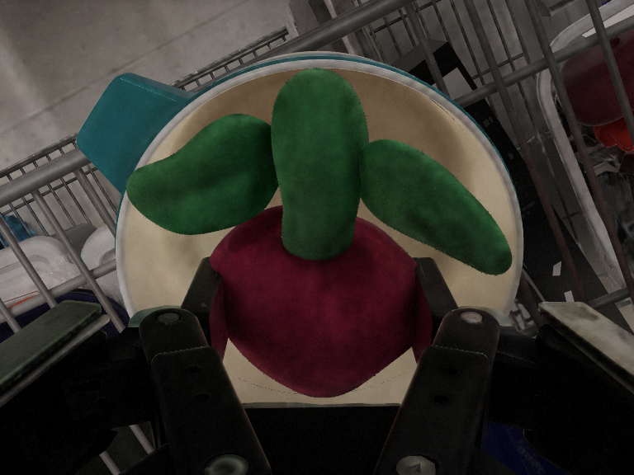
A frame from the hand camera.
The magenta plush vegetable at pixel <320, 317> appears at a camera distance of 15.9 cm.
The point at <136, 174> and the magenta plush vegetable at pixel <320, 317> are 5.4 cm apart.
Measured in 3D, the distance from the point at <12, 91> to the point at <473, 428> is 101.6 cm.
